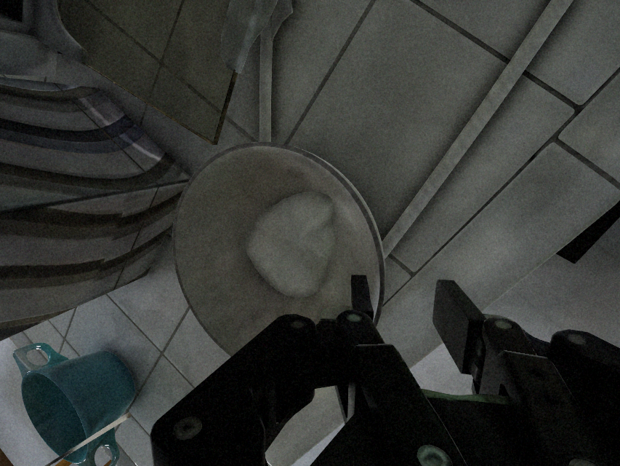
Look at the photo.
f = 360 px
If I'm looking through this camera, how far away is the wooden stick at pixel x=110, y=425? Somewhere near 274 mm.
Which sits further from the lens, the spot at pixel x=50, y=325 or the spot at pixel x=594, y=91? The spot at pixel x=50, y=325 is the farther one.
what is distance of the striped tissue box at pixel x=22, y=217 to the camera Close to 164 mm.
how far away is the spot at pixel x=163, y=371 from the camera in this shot 340 mm, roughly.
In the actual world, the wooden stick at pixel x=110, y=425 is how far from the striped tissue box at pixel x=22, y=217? ~193 mm
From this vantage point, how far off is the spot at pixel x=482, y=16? Looks like 170 mm.
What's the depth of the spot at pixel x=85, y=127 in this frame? Around 233 mm.
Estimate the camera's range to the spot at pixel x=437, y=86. I'd estimate 185 mm.
